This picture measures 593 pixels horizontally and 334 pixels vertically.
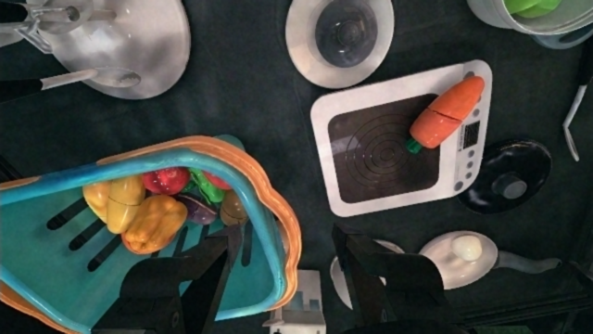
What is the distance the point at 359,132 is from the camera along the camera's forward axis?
0.255 m

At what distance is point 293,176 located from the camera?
31.9 centimetres

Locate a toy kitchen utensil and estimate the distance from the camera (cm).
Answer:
(53, 16), 13.8 cm

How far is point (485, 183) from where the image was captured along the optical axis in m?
0.311

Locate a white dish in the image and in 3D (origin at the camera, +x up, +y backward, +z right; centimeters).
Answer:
(338, 76), at (9.2, -25.3, 4.3)

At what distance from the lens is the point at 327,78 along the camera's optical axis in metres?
0.253

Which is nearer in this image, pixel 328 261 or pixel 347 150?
pixel 347 150

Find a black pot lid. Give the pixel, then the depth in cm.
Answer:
[527, 169], 30.2 cm

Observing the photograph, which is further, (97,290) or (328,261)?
(328,261)

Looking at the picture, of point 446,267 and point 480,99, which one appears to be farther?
point 446,267

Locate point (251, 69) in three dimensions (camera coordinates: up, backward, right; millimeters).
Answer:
(100, -255, -46)

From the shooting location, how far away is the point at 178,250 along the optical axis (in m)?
0.382

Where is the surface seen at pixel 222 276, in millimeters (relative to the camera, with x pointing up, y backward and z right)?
(-59, -134, -40)

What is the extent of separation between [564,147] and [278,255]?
36.7 cm

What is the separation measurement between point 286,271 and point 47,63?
31.3cm

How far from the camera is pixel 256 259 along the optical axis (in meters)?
0.280

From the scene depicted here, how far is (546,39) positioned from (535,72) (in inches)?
2.96

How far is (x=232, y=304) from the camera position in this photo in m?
0.249

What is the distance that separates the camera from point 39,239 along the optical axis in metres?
0.237

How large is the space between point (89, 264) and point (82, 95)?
0.839ft

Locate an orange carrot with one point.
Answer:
[433, 121]
